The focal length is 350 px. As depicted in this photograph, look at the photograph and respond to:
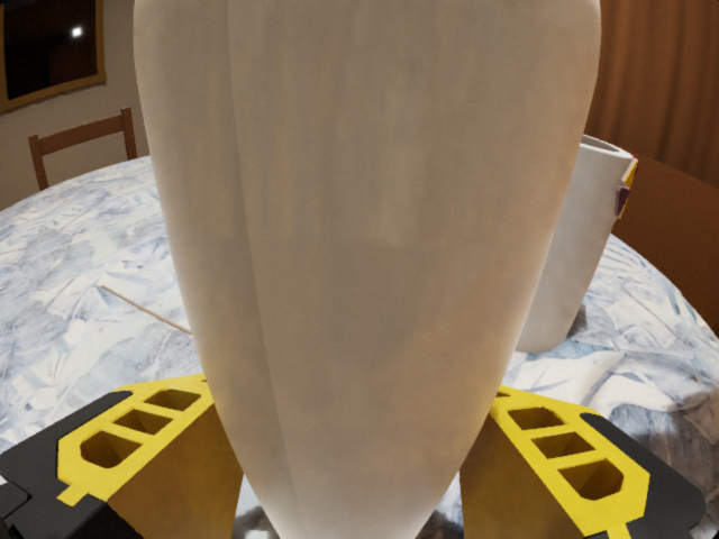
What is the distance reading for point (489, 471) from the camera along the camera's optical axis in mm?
61

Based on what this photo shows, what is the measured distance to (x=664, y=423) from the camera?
0.520 feet

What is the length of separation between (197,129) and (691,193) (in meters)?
1.05

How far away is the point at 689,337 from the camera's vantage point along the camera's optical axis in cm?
23.1

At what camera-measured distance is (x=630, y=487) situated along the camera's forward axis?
0.03 m

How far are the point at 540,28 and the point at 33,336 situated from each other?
35.4cm

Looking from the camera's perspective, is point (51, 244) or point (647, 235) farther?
point (647, 235)

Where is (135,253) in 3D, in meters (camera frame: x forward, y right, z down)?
(0.321, -0.244, -0.018)

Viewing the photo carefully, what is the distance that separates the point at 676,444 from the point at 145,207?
2.088ft

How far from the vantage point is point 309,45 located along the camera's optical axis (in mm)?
16

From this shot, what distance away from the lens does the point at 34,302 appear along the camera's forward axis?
235 mm

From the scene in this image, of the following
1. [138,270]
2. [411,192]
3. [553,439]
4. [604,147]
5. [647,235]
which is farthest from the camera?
[647,235]

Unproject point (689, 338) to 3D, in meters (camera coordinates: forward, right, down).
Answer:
(0.230, 0.331, 0.069)

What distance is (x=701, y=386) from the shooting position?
17.8cm

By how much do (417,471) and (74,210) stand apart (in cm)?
62.6

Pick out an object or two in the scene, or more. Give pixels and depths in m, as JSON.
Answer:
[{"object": "chair", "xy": [109, 124], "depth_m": 0.891}]

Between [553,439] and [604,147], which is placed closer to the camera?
[553,439]

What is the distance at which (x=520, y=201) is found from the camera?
24 mm
